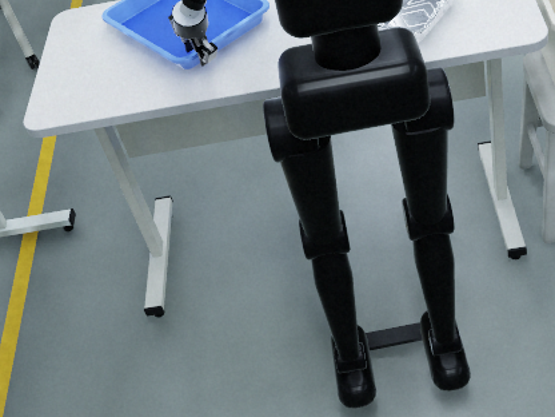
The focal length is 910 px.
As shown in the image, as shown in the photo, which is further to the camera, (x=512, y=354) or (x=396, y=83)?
(x=512, y=354)

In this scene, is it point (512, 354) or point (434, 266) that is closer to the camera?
point (434, 266)

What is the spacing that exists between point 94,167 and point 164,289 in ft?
2.346

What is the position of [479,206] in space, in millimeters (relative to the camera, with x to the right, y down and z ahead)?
(602, -6, 2669)

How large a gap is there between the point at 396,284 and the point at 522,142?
57.9 centimetres

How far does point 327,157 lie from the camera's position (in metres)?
1.745

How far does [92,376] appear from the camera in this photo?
2535 mm

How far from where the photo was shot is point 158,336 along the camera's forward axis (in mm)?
2585

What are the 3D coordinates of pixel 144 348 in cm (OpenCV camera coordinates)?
(-37.0, 38.9, 256.5)

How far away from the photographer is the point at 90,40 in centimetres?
230.7

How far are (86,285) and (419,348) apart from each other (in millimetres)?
1046

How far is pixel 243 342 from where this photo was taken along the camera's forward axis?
2503mm

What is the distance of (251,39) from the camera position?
7.109ft

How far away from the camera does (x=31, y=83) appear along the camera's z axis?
3.619m

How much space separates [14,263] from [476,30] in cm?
166.8

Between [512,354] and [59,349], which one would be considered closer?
[512,354]

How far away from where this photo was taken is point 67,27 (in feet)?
7.792

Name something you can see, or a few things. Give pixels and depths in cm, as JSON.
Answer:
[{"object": "stool", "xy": [546, 112], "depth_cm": 227.1}]
